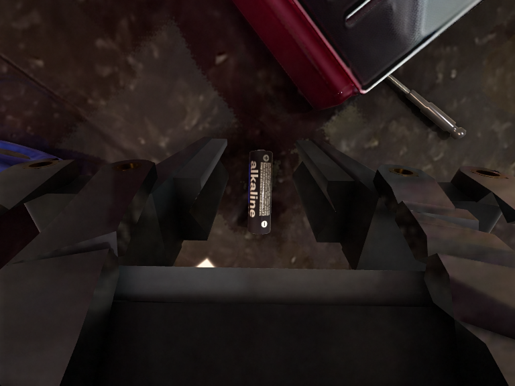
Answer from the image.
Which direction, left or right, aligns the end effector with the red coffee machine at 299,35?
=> Right
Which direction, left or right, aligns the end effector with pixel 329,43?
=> Right
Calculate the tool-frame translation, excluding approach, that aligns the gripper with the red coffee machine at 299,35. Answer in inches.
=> 0.7 in right / 2.2 in up
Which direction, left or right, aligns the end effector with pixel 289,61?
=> Right
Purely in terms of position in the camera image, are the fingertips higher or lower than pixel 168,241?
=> Higher
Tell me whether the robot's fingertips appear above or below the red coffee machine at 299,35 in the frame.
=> Below
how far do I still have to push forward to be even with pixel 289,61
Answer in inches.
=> 0.9 in
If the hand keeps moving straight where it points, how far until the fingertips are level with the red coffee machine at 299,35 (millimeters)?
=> 9 mm
